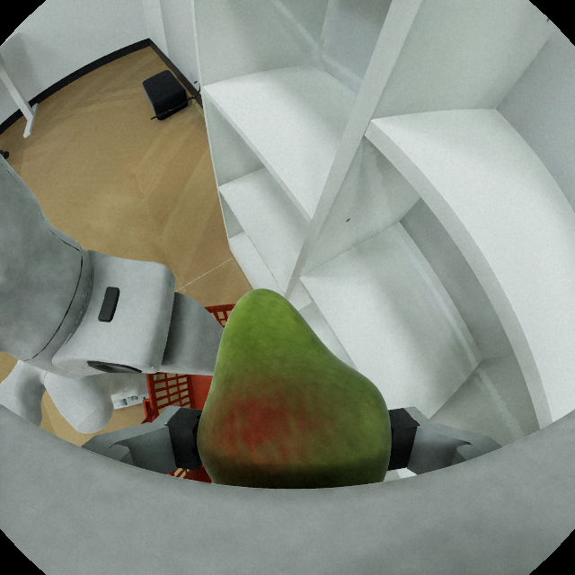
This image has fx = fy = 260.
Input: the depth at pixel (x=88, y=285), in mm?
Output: around 119 mm
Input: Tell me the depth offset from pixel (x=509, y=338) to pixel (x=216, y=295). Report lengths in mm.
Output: around 678 mm
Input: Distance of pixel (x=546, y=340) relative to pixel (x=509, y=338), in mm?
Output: around 25 mm
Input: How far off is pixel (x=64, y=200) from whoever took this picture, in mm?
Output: around 804 mm
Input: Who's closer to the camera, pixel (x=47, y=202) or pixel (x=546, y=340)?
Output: pixel (x=546, y=340)
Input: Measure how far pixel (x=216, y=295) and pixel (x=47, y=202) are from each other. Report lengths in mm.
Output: around 1004 mm
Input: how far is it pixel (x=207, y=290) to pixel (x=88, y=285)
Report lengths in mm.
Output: around 661 mm
